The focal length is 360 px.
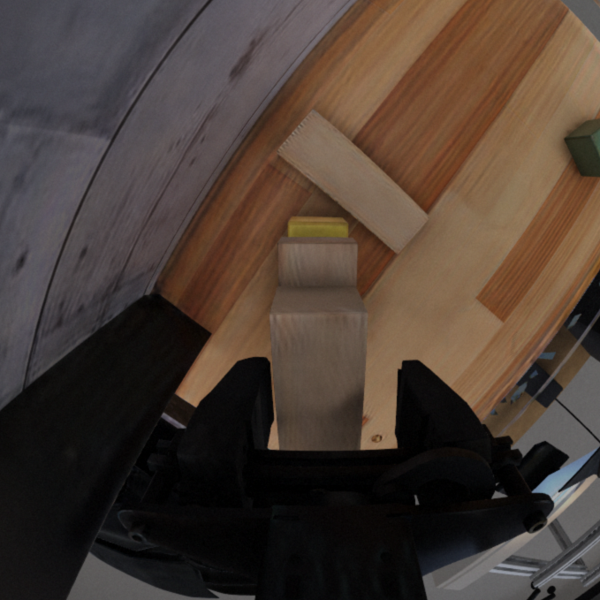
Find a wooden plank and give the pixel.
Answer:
(299, 262)

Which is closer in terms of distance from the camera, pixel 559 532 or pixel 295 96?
pixel 295 96

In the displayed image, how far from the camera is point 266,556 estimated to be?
0.169ft

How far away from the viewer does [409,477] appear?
0.066m

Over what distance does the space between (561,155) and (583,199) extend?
0.036 m

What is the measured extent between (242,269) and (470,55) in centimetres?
19.1

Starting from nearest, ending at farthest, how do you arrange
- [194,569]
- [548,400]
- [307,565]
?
[307,565] < [194,569] < [548,400]

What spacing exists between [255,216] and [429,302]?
11.5 centimetres

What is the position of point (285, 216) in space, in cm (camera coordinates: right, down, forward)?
(-0.8, -4.6, 19.4)

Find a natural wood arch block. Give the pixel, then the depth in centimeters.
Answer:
(300, 329), 10.3 centimeters

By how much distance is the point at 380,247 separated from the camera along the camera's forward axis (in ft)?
0.650

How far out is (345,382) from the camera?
0.108 metres

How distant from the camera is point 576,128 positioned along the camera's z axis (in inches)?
6.49

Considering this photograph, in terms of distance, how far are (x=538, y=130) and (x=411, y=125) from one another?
0.291ft

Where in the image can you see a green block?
[584, 144]

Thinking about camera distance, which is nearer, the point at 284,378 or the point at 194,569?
the point at 284,378

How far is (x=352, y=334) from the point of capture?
10.3 centimetres

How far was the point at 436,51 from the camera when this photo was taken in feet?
0.524

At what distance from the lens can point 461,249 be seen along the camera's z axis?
0.197 metres

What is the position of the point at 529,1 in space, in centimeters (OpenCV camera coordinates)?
(15.1, -19.9, 14.0)
